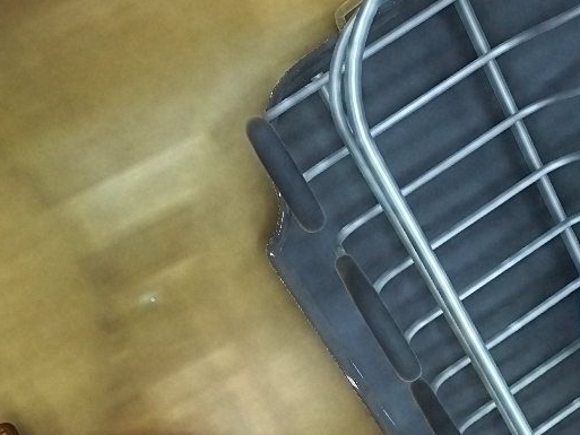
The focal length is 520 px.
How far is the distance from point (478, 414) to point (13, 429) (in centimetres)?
23.7

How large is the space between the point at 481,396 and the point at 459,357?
1.15 inches

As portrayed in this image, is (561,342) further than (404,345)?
Yes

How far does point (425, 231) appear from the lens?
0.28 meters

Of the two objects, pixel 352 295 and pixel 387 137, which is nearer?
pixel 352 295

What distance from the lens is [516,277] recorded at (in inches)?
11.33

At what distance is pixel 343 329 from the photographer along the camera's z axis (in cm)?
27.7

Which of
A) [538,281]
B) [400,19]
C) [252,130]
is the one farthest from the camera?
[538,281]

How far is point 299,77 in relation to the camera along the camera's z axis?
24.9 cm

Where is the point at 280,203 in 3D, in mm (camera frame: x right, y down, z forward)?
(-4, -6, 249)

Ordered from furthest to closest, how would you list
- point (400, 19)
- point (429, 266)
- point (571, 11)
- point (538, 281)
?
point (538, 281) → point (400, 19) → point (571, 11) → point (429, 266)

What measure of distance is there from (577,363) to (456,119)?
162 mm

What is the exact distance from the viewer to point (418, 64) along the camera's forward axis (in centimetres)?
26.0

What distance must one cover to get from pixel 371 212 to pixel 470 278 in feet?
0.28

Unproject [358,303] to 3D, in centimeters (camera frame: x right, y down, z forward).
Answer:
(2.1, 2.7, 16.0)

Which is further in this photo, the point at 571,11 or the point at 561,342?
the point at 561,342

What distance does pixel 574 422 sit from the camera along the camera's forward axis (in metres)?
0.31

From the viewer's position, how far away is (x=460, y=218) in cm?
27.7

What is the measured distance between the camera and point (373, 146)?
16.4cm

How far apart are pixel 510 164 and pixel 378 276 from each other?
0.292 ft

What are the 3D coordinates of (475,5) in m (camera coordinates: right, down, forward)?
(0.088, -0.100, 0.260)

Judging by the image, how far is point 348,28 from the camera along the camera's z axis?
0.631ft

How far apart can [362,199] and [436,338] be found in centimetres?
9.0
